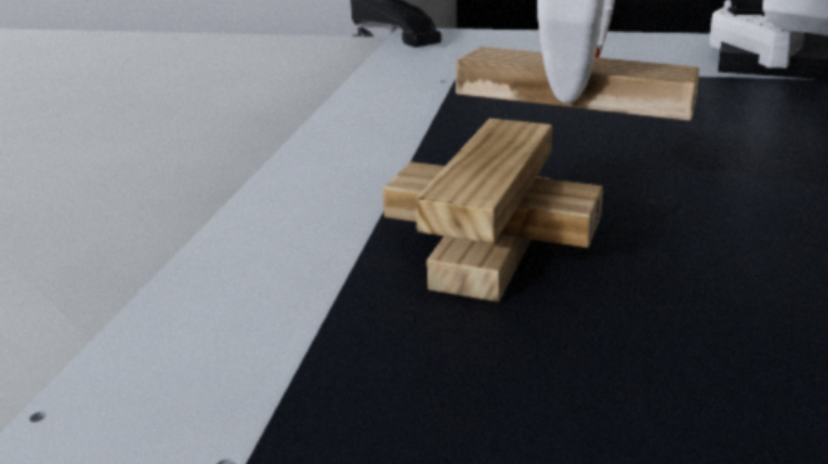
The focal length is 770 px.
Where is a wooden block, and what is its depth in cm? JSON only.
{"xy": [508, 67], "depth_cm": 20.8}
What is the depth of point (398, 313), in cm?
20.8
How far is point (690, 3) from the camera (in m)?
0.765
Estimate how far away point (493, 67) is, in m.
0.209
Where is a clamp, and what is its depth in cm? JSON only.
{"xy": [428, 33], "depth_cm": 47.3}
